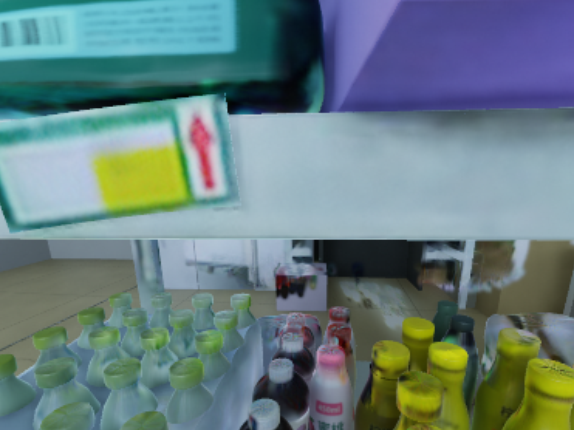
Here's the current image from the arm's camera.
From the camera's viewpoint, the closer of pixel (x=557, y=336) and pixel (x=71, y=99) is pixel (x=71, y=99).
The range from the camera to pixel (x=531, y=385) is 26.3 cm.
From the lens, pixel (x=184, y=426) is about 23.0 cm away.
Straight-line distance, pixel (x=557, y=336) to pixel (x=92, y=8): 70.0 cm.
From where the picture was taken, pixel (x=132, y=8) is about 12.4 cm away.
Out of pixel (x=423, y=354) and pixel (x=92, y=8), closest to the camera is pixel (x=92, y=8).
